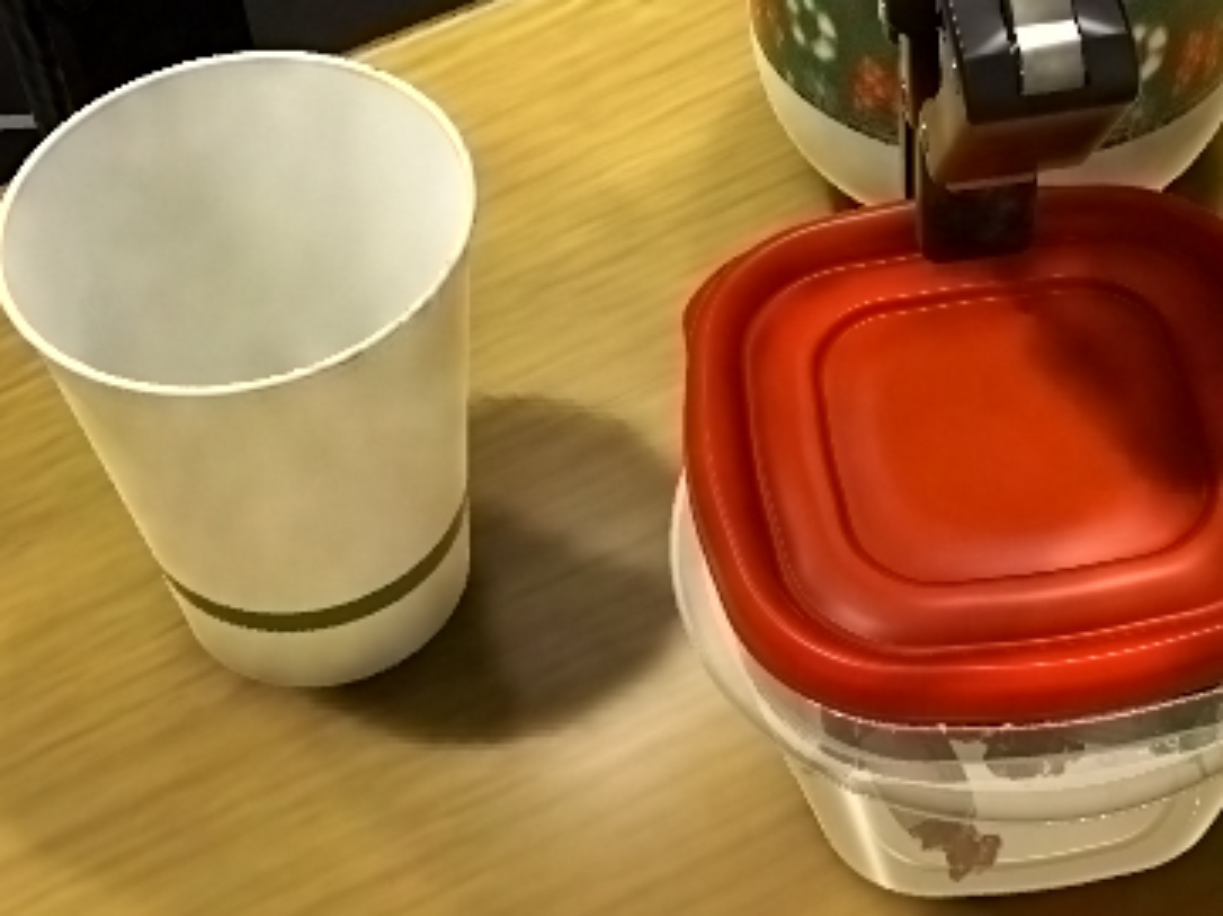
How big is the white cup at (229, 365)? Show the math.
Actual size ≈ 12.4 cm
Edges: (224, 665), (236, 54)
Size in the image = √((236 − 224)² + (665 − 54)²) = 611 px
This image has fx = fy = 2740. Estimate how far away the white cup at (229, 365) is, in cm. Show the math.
Depth = focal length × actual size / size in the image = 2740 × 12.4 / 611 = 55.6 cm
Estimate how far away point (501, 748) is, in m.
0.55
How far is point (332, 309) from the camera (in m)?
0.57
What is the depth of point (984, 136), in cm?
42.3
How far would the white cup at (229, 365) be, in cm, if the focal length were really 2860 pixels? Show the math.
Depth = focal length × actual size / size in the image = 2860 × 12.4 / 611 = 58.0 cm
